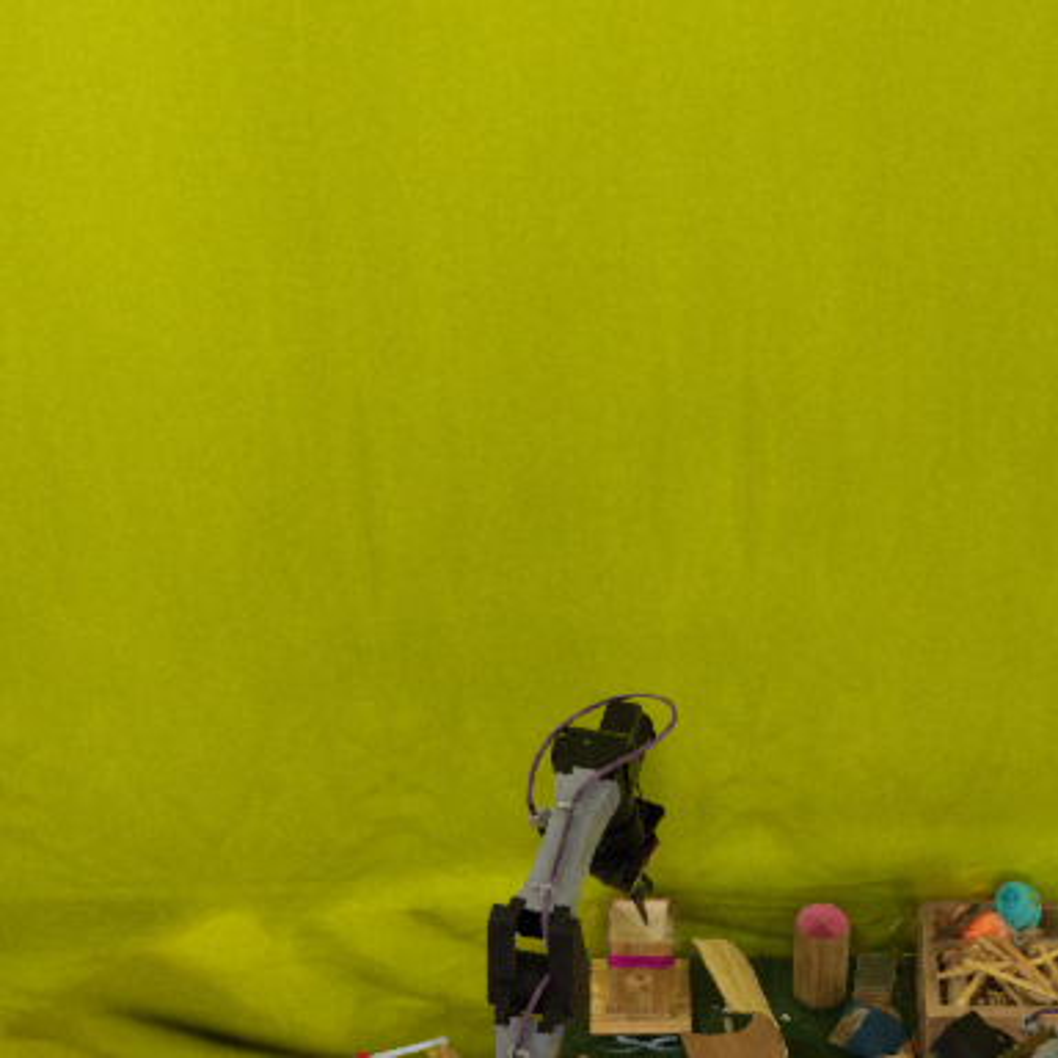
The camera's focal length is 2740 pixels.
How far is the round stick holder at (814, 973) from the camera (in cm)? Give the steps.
True span ≈ 12.1 cm
Edges: (822, 903), (822, 1007)
Span in the image = 1007 - 903 = 104 px
Distance = focal length * true span / span in the image = 2740 * 12.1 / 104 = 318.8 cm
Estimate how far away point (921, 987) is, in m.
3.16
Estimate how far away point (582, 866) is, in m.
2.80
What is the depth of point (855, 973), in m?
3.26
